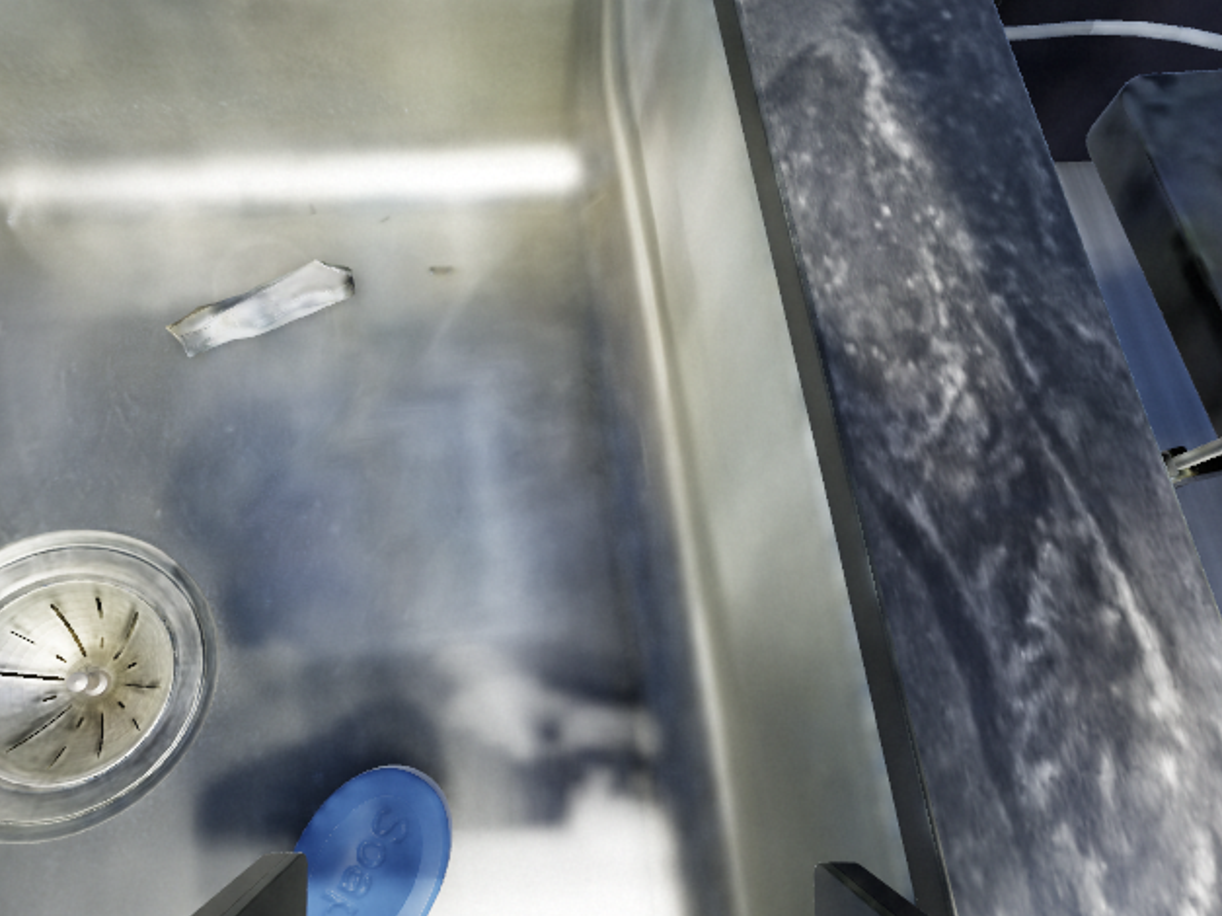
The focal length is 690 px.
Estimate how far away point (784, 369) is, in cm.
20.4
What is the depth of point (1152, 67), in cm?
115.9
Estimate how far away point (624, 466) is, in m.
0.33
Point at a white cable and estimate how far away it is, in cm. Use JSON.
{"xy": [1010, 32], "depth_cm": 53.7}
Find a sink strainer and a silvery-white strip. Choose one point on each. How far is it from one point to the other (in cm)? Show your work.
Sink strainer: at (39, 673), depth ≈ 31.2 cm
Silvery-white strip: at (209, 328), depth ≈ 33.1 cm
Gap in the image plane ≈ 17.6 cm
Depth gap = 33.1 − 31.2 = 1.9 cm
Total distance = √(gap in the image plane² + depth gap²) = √(17.6² + 1.9²) = 17.7 cm
